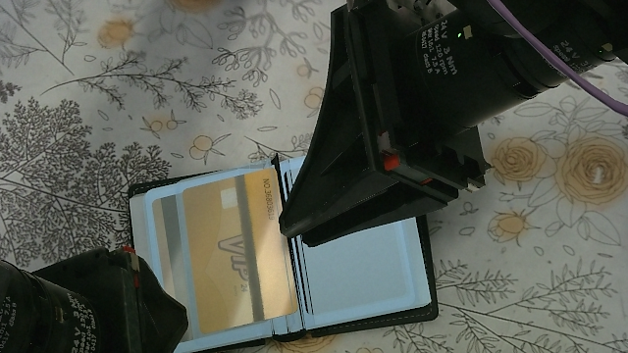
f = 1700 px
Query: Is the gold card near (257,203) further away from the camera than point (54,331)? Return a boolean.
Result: true
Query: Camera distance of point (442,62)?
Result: 83.4cm from the camera.
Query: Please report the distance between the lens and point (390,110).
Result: Depth: 83.5cm.
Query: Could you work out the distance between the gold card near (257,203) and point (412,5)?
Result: Close to 13.6cm.
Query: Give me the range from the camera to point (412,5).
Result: Depth: 88.8cm.
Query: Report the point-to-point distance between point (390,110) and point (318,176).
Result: roughly 7.0cm
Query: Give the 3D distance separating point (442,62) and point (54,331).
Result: Roughly 23.3cm in a straight line.
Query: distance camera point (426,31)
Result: About 84.9cm from the camera.
